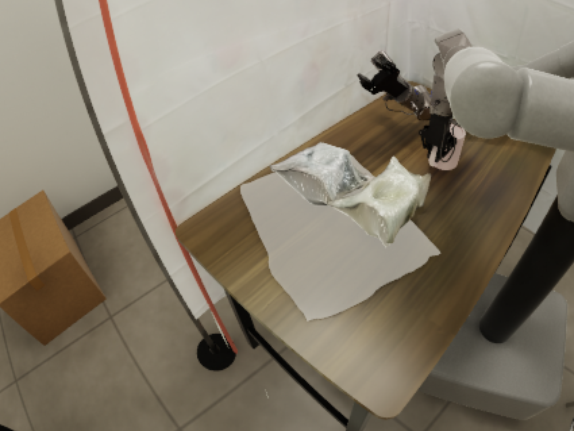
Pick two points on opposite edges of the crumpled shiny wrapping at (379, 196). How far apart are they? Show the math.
True span ~ 15.7 cm
Opposite edges: (357, 224), (404, 167)
Apparent span = sqrt((404 - 357)**2 + (224 - 167)**2) = 74 px
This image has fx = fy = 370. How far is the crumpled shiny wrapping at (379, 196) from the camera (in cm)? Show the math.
Depth = focal length * true span / apparent span = 370 * 15.7 / 74 = 78.5 cm
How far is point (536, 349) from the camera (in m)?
1.034
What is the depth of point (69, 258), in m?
1.134
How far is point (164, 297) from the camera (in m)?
1.409
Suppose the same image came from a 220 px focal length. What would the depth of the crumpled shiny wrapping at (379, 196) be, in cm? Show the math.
Depth = focal length * true span / apparent span = 220 * 15.7 / 74 = 46.7 cm
